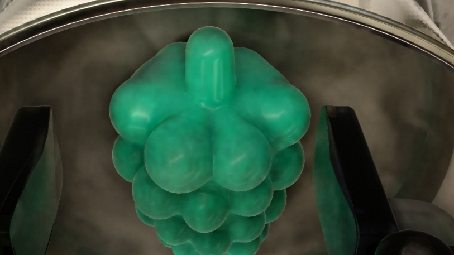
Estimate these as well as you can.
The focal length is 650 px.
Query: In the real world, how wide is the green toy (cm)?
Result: Approximately 4.4 cm
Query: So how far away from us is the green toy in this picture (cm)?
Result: Approximately 12.9 cm
